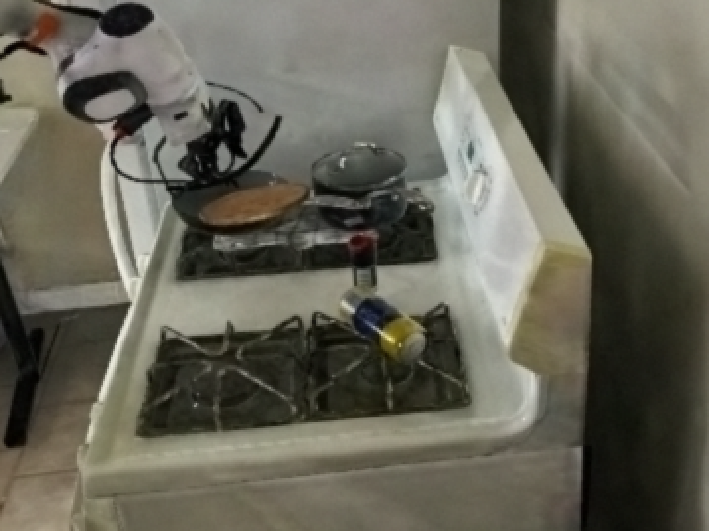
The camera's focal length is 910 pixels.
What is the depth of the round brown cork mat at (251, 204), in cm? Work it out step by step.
Actual span ~ 18.1 cm
Endpoints: (201, 217), (309, 190)
Apparent span = sqrt((309 - 201)**2 + (217 - 190)**2) = 111 px
Distance = focal length * actual span / apparent span = 910 * 18.1 / 111 = 148.4 cm
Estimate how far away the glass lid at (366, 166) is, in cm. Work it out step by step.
Actual span ~ 16.3 cm
Endpoints: (312, 166), (406, 166)
Apparent span = 406 - 312 = 94 px
Distance = focal length * actual span / apparent span = 910 * 16.3 / 94 = 157.8 cm
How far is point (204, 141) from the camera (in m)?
1.413
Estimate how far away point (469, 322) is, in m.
1.369
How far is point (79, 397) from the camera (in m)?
2.717
